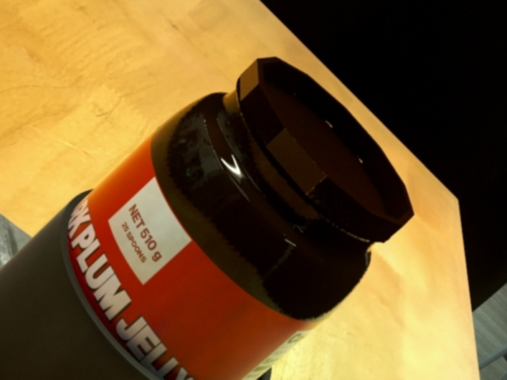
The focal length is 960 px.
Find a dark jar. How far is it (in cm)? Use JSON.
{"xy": [184, 270], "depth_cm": 23.7}
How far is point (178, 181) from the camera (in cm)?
23.9
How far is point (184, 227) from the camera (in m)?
0.236
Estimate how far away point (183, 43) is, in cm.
64.0
